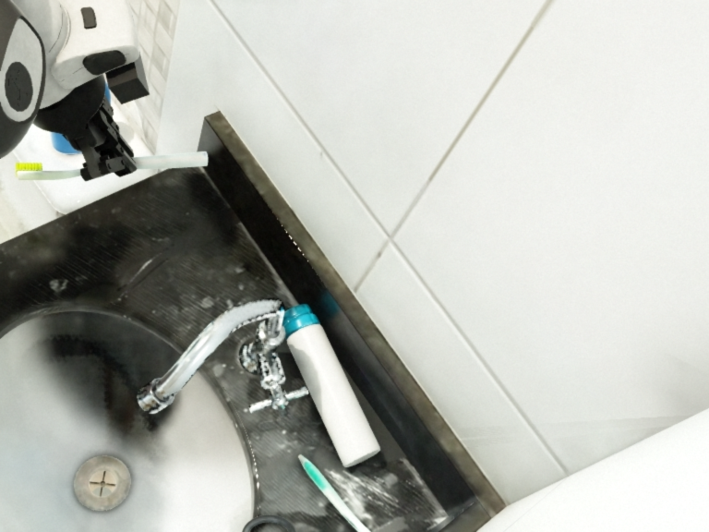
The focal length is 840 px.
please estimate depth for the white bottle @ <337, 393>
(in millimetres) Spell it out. Eight hundred thirty-two millimetres.
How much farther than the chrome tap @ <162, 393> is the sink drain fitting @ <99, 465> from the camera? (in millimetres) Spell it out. Two hundred seventy-eight millimetres.
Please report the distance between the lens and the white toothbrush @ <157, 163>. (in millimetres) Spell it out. Eight hundred fifty-four millimetres.
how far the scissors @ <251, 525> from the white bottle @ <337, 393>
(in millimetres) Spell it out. One hundred forty-seven millimetres.
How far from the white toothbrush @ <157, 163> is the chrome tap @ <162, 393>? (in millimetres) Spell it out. Three hundred fifteen millimetres.
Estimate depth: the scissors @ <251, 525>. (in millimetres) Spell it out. Seven hundred eighty-two millimetres.
